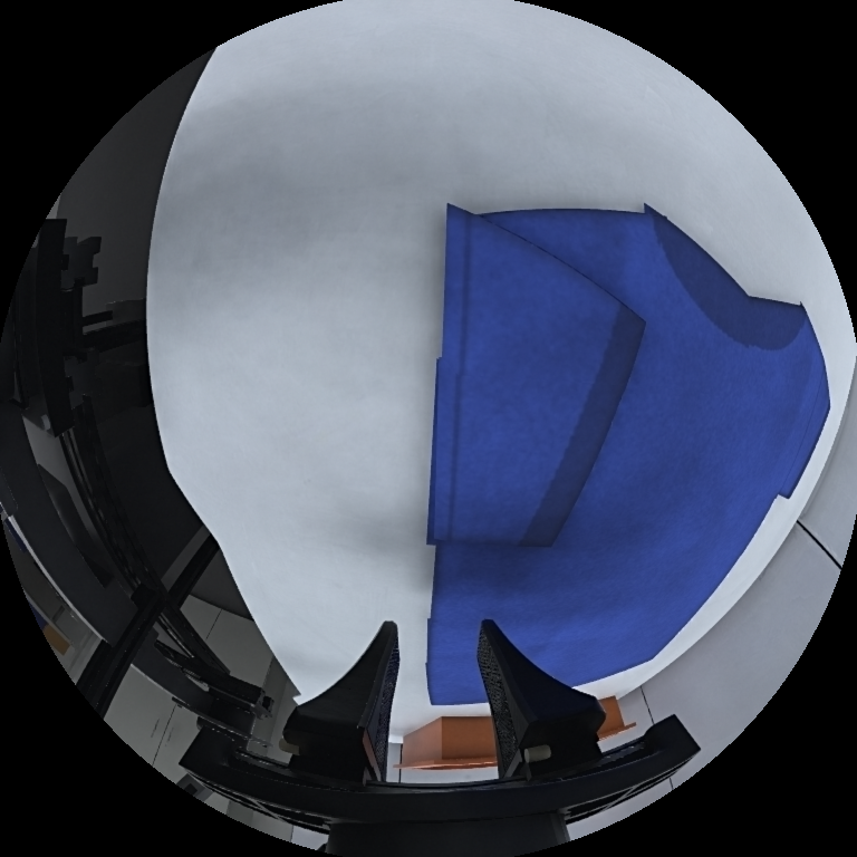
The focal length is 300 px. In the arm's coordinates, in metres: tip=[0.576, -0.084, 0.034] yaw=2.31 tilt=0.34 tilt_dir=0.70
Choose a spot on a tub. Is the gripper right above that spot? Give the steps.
Tub: pixel (464, 739)
Spot straight below the gripper: (438, 593)
Offset right in the picture ≈ 0.045 m
Offset up in the picture ≈ -0.345 m
Picture right, in the arm's axes = (cos(yaw), sin(yaw)) = (cos(2.31), sin(2.31)) = (-0.674, 0.739)
Picture up, in the arm's axes = (-sin(yaw), cos(yaw)) = (-0.739, -0.674)
Move = offset right · picture right + offset up · picture up = 0.045 · (-0.674, 0.739) + (-0.345) · (-0.739, -0.674) = (0.225, 0.266) m
New position = tip + move = (0.576, -0.084) + (0.225, 0.266) = (0.801, 0.182) m
Length of the move = √(0.225² + 0.266²) = 0.348 m
Lined up (within 0.02 m)? 0.348 ≥ 0.02, so no
